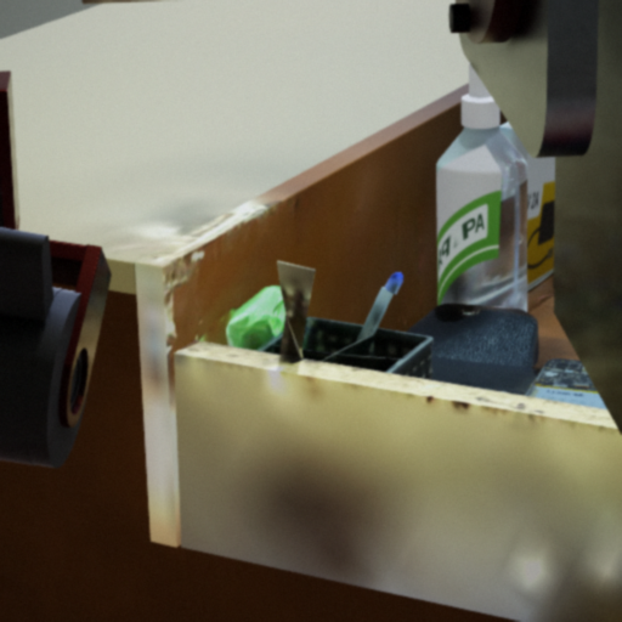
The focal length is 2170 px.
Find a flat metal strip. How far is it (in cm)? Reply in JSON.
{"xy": [297, 281], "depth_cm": 117.0}
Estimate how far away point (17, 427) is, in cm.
91.0
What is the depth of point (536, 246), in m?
1.593
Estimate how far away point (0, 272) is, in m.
0.895
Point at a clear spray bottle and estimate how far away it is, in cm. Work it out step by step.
Position in the image: (465, 259)
Endpoints: (437, 218), (527, 218)
Size in the image = 527 - 437 = 90 px
True size ~ 6.1 cm
Depth = focal length * true size / size in the image = 2170 * 6.1 / 90 = 147.1 cm
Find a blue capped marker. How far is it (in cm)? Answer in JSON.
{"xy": [367, 328], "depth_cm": 126.5}
